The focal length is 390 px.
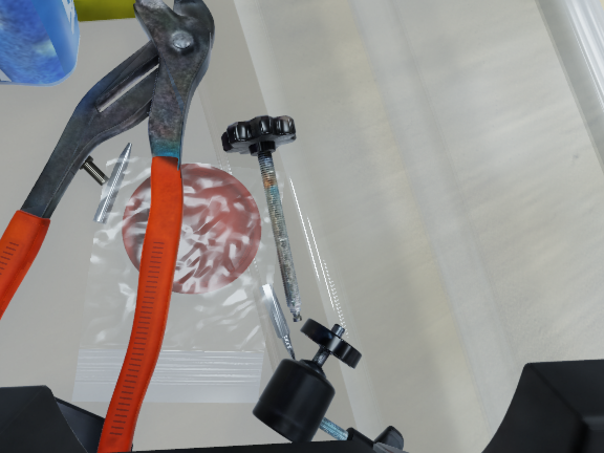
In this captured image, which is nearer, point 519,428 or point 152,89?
point 519,428

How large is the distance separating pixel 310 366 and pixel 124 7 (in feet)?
0.634

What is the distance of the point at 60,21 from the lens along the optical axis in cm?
15.6

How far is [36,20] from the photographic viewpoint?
0.143m

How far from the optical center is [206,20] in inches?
7.99

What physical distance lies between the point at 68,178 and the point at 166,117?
0.161 ft

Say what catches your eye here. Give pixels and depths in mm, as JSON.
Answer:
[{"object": "red handled pliers", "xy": [185, 54], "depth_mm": 191}, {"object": "threaded rod", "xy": [253, 135], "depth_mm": 176}]

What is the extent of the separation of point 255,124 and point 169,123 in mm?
41

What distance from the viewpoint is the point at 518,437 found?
2.04 inches

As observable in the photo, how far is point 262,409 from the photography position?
16.1 cm

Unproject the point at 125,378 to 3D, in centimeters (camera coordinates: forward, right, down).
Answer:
(14.8, -6.6, 5.7)

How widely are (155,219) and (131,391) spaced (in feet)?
0.220

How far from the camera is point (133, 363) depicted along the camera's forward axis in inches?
5.90

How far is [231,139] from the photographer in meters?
0.177

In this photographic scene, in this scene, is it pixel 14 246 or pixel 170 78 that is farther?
pixel 170 78

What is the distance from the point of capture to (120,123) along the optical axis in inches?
7.05

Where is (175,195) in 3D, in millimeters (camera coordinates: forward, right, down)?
(171, -55, -13)
